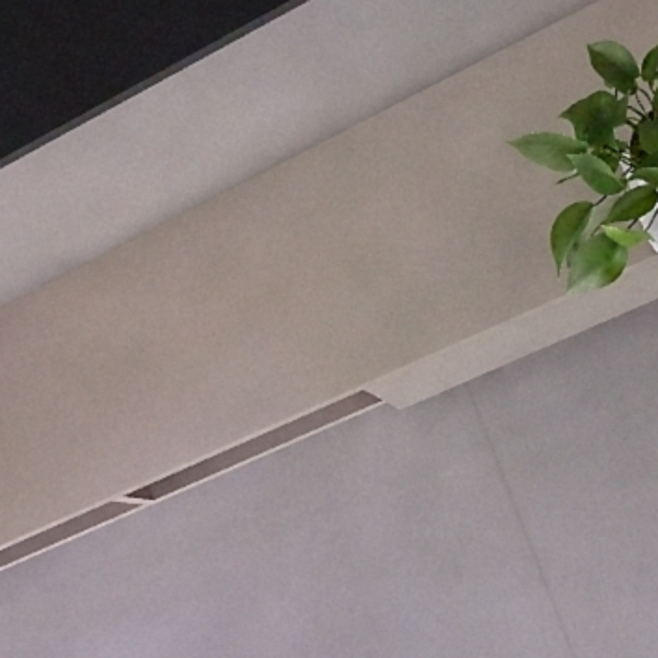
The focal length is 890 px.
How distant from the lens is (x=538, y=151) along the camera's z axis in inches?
34.78

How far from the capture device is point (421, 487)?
1330mm

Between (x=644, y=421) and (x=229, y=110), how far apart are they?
2.320ft

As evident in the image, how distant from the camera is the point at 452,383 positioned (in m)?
1.244

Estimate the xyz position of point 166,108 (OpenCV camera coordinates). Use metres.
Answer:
(-0.189, -0.259, 1.053)

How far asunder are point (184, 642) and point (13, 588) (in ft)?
1.148

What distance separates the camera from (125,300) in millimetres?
1266

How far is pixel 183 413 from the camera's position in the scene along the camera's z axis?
118.5 cm

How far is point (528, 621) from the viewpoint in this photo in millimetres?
1225

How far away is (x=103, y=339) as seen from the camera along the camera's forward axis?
1263 millimetres

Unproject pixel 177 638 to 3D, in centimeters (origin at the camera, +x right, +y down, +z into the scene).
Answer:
(-23.8, 49.2, 141.9)

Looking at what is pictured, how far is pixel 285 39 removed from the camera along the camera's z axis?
3.302 feet

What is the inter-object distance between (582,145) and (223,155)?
0.498 m

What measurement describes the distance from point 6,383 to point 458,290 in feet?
2.216

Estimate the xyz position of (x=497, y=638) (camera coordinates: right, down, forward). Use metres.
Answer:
(0.238, 0.436, 1.236)

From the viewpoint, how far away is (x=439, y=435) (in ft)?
4.395
